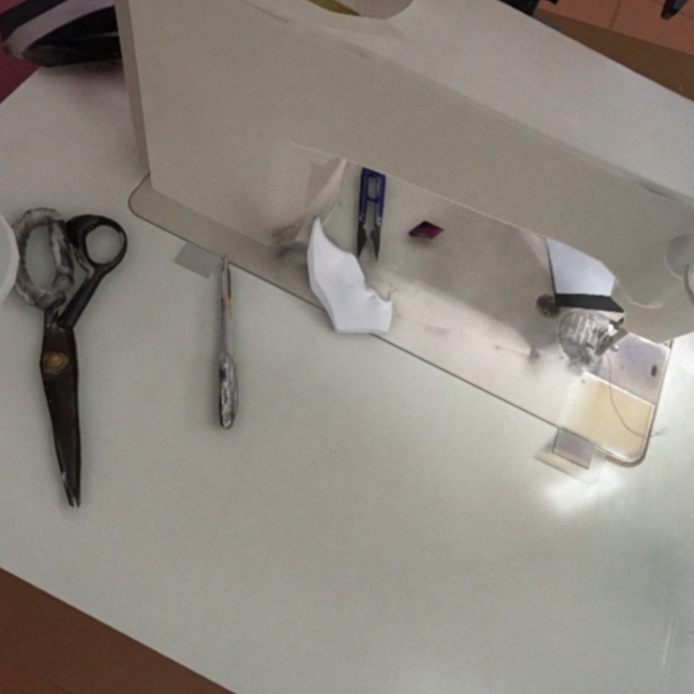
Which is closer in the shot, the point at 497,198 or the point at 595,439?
the point at 497,198

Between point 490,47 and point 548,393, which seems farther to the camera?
point 548,393

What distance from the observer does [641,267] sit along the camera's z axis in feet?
1.367

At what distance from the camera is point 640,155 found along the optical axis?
0.376 metres

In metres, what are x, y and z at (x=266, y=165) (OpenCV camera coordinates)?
(-0.058, -0.132, 0.479)

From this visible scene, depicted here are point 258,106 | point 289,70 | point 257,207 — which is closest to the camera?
point 289,70

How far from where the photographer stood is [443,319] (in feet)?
1.852

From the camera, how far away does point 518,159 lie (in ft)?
1.261

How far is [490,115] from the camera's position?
371 mm

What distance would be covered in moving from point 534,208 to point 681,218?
82 millimetres

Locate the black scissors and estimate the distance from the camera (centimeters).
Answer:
[56, 370], 47.0 centimeters

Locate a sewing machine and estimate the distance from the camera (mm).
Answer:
(579, 152), 370 mm

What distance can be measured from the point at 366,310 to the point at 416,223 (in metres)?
0.115

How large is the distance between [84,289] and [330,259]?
0.193 metres

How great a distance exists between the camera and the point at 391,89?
1.250 ft

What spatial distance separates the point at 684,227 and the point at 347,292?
0.823 feet

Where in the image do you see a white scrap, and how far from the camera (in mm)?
[365,315], 537 mm

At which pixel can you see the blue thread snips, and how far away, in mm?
(363, 196), 597 mm

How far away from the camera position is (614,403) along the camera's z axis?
0.559m

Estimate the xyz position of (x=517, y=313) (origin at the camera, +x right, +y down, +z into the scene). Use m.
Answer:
(0.149, -0.029, 0.581)

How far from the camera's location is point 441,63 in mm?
379
